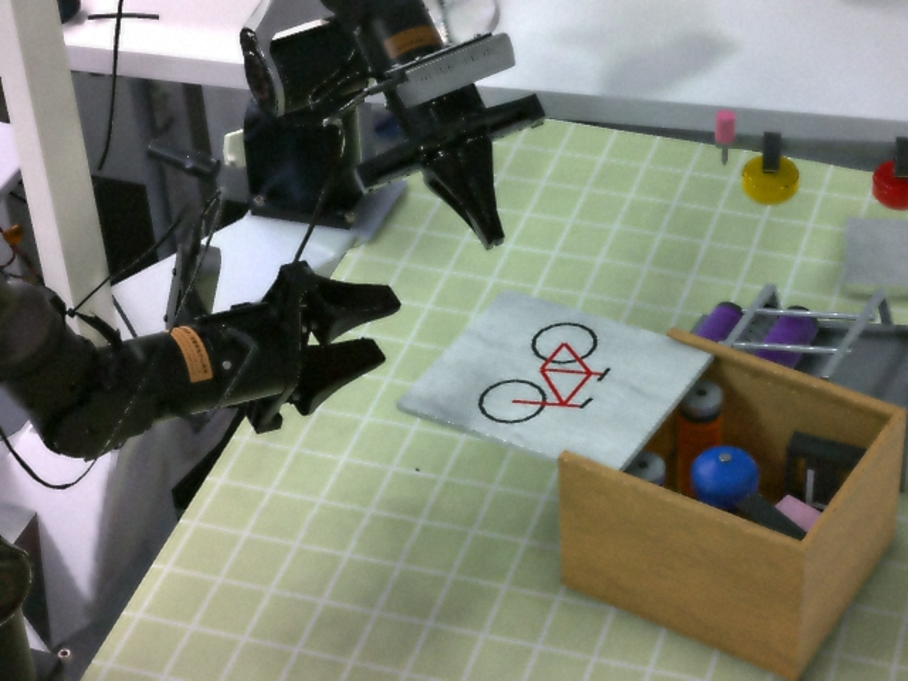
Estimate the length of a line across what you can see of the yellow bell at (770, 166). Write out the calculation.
Actual size ≈ 5.9 cm
Opposite edges: (770, 132), (770, 205)
Size in pixels = 205 − 132 = 73 px
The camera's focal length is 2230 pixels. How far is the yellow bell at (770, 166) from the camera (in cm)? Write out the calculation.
Distance = focal length × actual size ÷ size in pixels = 2230 × 5.9 ÷ 73 = 180.2 cm
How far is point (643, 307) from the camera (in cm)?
179.9
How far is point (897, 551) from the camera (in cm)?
157.8
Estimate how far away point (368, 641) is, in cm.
152.5
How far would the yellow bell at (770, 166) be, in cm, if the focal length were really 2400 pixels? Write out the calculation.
Distance = focal length × actual size ÷ size in pixels = 2400 × 5.9 ÷ 73 = 194.0 cm
